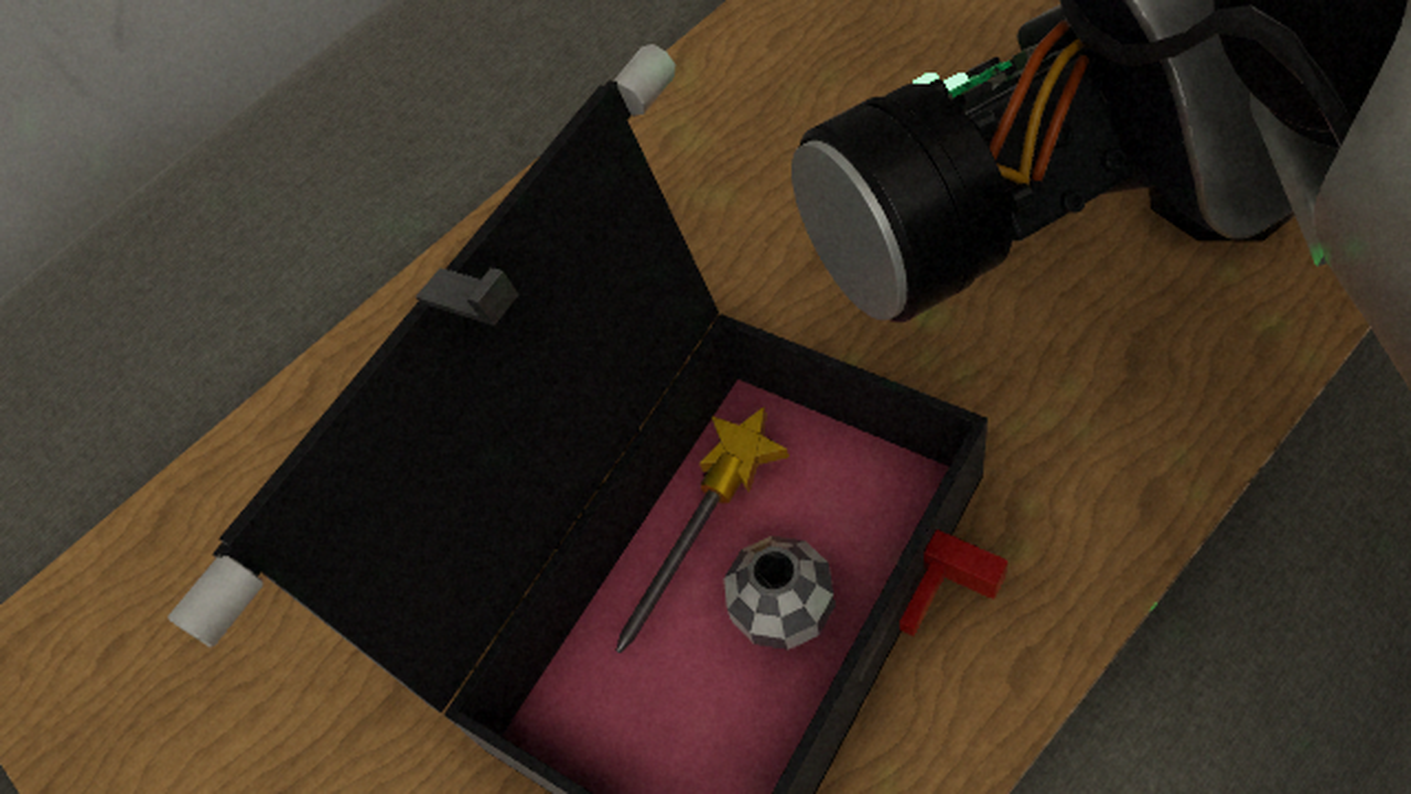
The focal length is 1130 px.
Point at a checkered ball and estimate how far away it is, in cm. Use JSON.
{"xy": [768, 605], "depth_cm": 28.7}
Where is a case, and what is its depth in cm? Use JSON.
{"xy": [530, 376], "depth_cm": 27.5}
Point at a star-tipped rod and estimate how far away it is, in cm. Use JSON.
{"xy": [733, 448], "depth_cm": 33.3}
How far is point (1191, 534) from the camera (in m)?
0.309
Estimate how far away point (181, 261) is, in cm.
46.1
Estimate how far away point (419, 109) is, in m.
0.489
